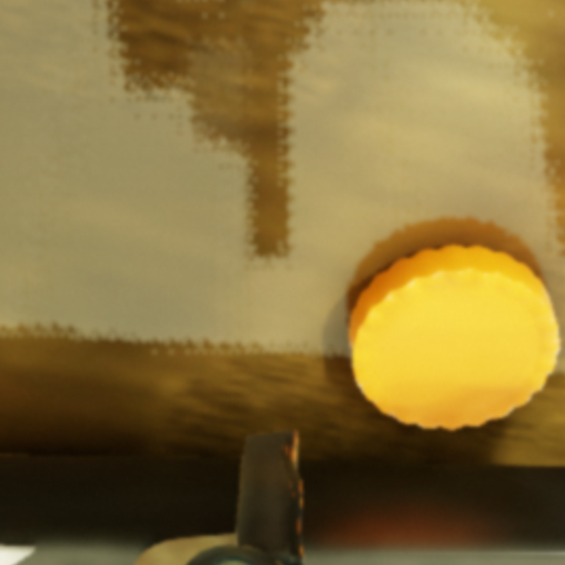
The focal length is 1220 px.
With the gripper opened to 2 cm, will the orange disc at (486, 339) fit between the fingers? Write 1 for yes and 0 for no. 0
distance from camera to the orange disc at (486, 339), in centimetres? 18.6
